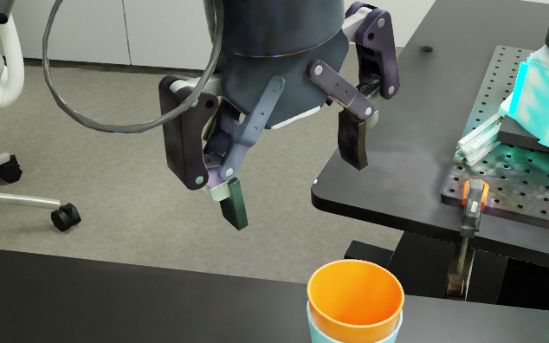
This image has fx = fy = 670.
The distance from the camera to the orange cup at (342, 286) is 58.2 cm.
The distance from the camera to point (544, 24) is 122.1 cm.
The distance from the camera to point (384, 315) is 57.4 cm.
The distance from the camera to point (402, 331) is 64.4 cm.
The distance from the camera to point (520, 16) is 125.6 cm.
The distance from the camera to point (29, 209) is 201.9 cm.
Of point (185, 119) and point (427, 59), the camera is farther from point (427, 59).
